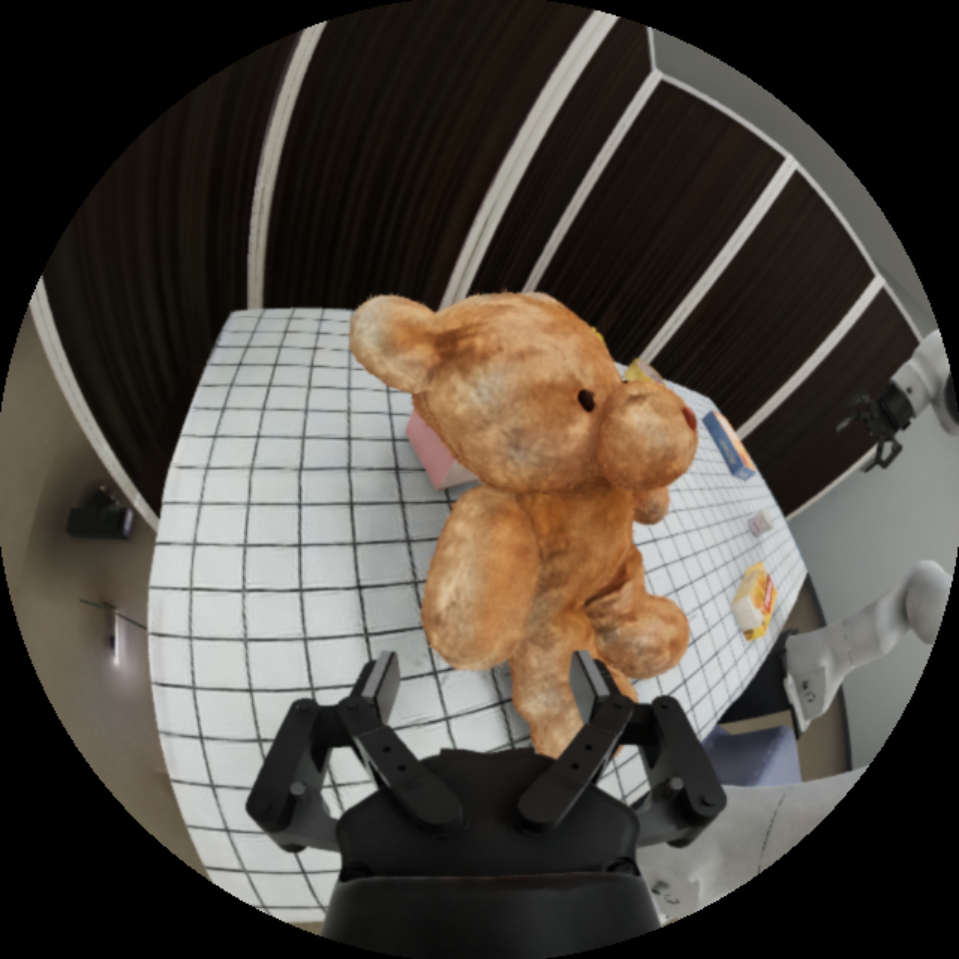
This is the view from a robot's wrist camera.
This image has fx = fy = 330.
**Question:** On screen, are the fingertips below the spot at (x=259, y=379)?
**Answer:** yes

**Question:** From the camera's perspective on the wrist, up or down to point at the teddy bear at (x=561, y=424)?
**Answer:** up

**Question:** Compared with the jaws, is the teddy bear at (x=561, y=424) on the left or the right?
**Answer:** right

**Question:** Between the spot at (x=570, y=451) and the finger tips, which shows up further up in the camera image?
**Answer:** the spot at (x=570, y=451)

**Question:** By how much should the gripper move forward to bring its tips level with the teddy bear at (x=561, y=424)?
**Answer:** 2.7 cm

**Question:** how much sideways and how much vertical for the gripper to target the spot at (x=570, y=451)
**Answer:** 4.4 cm right and 10.4 cm up

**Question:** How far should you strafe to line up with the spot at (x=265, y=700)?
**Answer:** 15.3 cm left

